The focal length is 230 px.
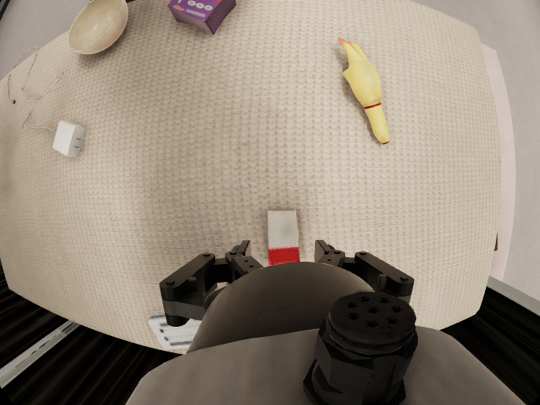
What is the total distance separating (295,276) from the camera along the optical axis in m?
0.064

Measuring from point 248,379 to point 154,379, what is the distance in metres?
0.019

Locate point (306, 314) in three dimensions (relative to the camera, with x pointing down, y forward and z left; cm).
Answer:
(2.3, 4.3, -0.8)

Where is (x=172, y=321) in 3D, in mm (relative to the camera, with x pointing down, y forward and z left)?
(63, 103, 52)

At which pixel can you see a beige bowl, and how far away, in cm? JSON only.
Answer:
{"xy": [111, 15], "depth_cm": 23.1}

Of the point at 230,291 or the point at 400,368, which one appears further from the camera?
the point at 230,291

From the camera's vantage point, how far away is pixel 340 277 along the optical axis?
0.065 m

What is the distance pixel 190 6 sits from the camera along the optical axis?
20.8cm

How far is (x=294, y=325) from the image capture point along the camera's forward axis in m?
0.040

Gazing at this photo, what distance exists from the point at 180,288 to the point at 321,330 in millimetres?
106

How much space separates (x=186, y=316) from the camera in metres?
0.103

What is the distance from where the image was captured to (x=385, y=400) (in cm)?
1.4

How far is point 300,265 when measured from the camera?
72 millimetres

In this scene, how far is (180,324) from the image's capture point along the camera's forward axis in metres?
0.105

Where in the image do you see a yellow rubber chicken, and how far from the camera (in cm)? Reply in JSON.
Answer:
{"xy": [368, 89], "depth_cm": 22.8}

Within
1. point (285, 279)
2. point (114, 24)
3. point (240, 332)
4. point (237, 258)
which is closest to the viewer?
point (240, 332)

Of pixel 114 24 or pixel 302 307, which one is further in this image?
pixel 114 24

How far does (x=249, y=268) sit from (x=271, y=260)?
0.493 ft

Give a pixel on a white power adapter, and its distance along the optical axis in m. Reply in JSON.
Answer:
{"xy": [74, 133], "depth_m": 0.246}

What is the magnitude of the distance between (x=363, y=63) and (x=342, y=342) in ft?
0.962
